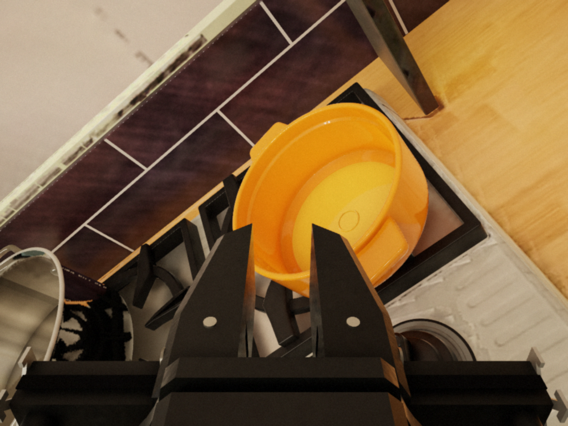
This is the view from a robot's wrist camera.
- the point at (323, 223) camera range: 0.251 meters
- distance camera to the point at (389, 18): 0.249 meters
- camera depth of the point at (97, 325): 0.270 meters
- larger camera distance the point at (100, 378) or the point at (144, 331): the point at (144, 331)
